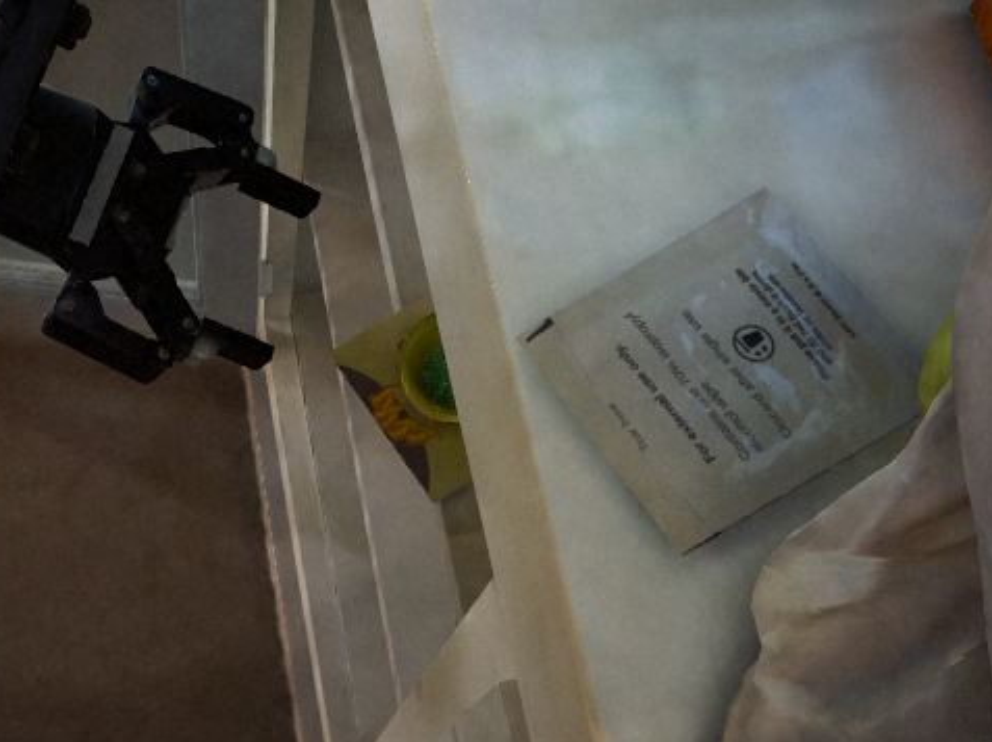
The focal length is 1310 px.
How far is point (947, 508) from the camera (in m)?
0.23
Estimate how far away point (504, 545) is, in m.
0.33
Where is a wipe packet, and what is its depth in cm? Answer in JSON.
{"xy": [716, 420], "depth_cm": 29.9}
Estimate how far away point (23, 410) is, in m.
1.41
